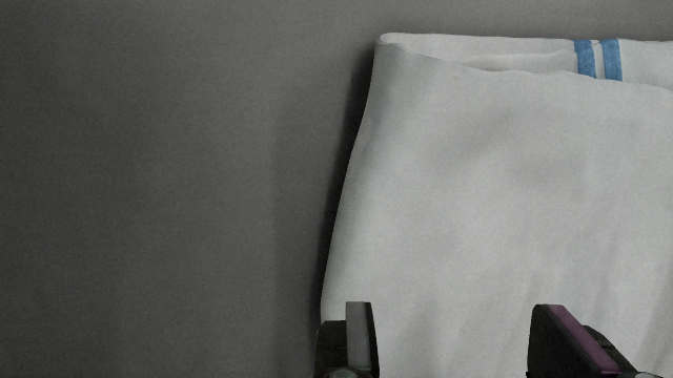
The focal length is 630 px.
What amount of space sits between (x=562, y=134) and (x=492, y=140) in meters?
0.03

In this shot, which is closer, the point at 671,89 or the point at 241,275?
the point at 241,275

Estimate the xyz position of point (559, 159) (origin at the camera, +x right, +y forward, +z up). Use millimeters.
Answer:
(83, 232, 11)

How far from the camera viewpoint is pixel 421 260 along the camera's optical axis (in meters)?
0.22

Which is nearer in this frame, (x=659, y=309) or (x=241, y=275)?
(x=241, y=275)

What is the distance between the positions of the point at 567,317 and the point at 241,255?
0.11 metres

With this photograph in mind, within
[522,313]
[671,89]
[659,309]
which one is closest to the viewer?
[522,313]

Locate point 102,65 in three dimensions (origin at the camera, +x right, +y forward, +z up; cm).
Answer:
(-7.1, 19.1, 3.8)

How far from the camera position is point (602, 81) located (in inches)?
9.17

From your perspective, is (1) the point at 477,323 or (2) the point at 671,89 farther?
(2) the point at 671,89

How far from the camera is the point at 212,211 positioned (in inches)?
8.40

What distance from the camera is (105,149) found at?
0.20 metres

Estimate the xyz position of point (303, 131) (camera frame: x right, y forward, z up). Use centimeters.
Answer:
(-1.2, 21.9, 2.0)

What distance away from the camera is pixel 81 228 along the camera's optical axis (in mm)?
199

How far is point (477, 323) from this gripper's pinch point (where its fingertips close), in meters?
0.07

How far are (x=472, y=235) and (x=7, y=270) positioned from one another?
15.4 centimetres

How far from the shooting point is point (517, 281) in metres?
0.24

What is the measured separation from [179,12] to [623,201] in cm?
18.7

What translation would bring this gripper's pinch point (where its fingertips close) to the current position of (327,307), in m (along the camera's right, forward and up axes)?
(-0.032, 0.052, -0.002)

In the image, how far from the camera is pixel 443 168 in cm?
20.6

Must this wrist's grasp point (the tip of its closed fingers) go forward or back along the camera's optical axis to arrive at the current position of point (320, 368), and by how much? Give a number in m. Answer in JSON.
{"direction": "back", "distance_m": 0.033}

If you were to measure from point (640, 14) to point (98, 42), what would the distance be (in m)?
0.21

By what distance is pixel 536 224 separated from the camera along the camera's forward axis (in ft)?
0.79

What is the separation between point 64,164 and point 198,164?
1.61 inches

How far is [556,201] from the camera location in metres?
0.24

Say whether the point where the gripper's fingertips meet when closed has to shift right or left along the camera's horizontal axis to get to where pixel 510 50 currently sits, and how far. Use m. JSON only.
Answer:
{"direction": "right", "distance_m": 0.036}

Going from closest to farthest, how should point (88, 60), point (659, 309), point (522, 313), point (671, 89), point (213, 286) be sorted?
point (88, 60) < point (213, 286) < point (522, 313) < point (671, 89) < point (659, 309)
